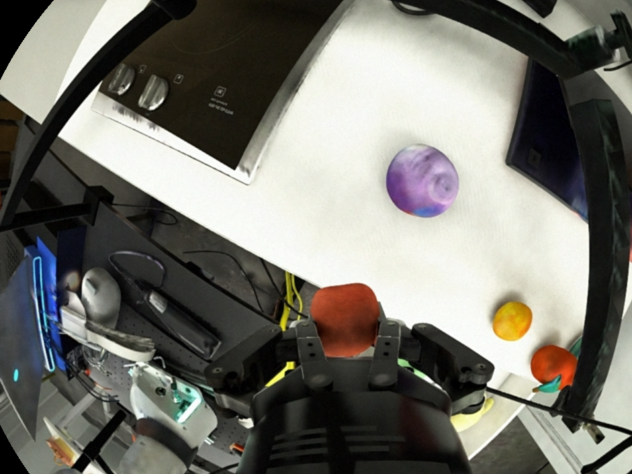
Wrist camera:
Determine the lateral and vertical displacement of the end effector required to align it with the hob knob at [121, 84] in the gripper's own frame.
left by 29.5 cm, then up by 25.9 cm
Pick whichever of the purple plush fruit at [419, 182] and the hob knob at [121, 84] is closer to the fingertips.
purple plush fruit
